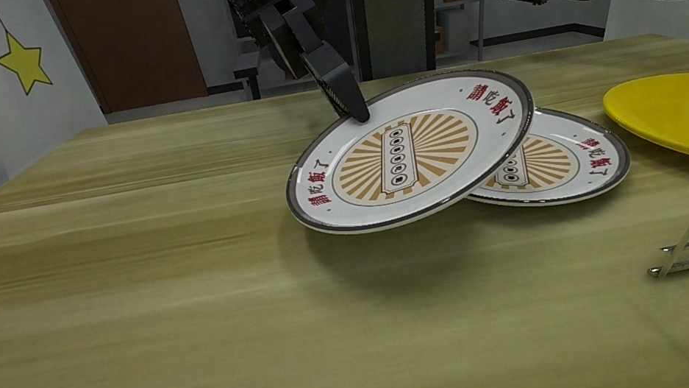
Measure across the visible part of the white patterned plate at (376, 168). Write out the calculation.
Physical span ≈ 16.9 cm
Edges: (291, 211), (530, 92)
Span in the image = √((530 − 291)² + (211 − 92)²) = 267 px
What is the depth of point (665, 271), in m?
0.192
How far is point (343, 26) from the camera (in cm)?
138.5
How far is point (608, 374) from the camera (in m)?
0.158
